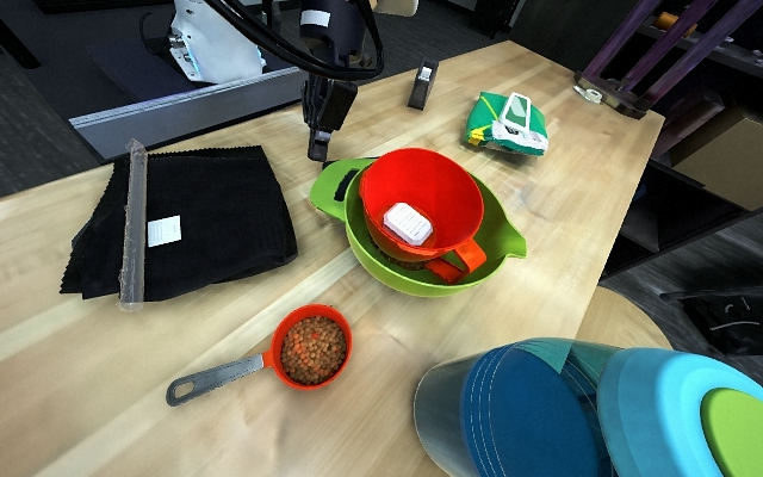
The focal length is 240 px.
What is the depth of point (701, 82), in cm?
108.9
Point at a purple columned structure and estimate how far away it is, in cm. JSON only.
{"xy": [606, 88], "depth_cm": 77.0}
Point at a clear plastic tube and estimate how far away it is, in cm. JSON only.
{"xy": [130, 287], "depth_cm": 20.4}
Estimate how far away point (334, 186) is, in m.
0.27
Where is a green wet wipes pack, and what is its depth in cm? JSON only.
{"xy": [526, 125], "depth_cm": 49.7}
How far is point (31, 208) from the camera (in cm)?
28.2
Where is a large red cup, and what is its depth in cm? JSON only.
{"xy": [447, 189], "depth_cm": 31.6}
